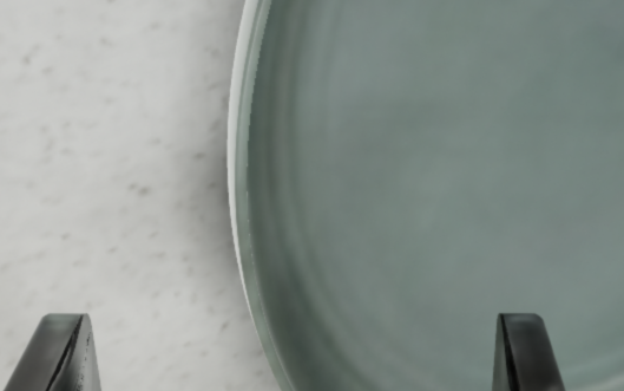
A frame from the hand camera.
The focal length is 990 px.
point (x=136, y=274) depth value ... 22 cm
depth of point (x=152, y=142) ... 21 cm
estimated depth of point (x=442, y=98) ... 23 cm
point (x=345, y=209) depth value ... 24 cm
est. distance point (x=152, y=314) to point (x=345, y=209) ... 5 cm
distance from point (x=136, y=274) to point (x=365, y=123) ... 6 cm
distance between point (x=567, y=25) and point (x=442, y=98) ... 4 cm
